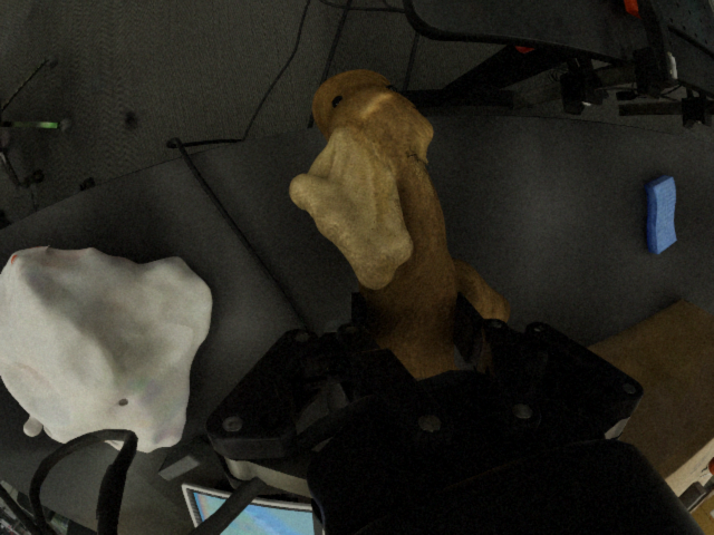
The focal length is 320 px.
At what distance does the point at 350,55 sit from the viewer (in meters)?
0.892

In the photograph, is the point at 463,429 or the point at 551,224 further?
the point at 551,224

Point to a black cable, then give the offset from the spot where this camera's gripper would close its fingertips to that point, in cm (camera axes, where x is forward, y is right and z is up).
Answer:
(264,269), offset (17.2, -12.7, 2.0)

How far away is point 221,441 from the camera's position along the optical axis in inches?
2.52

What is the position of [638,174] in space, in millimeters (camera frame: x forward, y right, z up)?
(326, 412, 136)

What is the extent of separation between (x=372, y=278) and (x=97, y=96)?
1476 mm

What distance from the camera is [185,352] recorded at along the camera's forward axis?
31.1 centimetres

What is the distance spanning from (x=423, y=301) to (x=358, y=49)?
1046mm

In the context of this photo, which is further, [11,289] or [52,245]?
[52,245]

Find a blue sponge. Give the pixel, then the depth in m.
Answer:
(658,196), 0.314 m

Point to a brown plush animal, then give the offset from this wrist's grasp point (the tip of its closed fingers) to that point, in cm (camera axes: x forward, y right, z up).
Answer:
[385,145], offset (-5.1, -1.5, 6.9)

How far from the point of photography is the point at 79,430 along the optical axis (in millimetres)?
234

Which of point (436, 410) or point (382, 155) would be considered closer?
point (436, 410)

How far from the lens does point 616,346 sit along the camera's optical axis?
383 mm

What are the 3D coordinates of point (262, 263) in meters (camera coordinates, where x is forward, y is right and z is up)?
(0.341, -0.103, 0.004)

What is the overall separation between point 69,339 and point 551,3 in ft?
1.473

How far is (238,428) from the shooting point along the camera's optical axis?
0.068m

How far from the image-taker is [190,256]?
34.8 centimetres

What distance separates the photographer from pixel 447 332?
0.150 meters

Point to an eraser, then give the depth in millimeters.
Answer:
(186, 453), 409 millimeters

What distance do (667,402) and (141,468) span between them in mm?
947
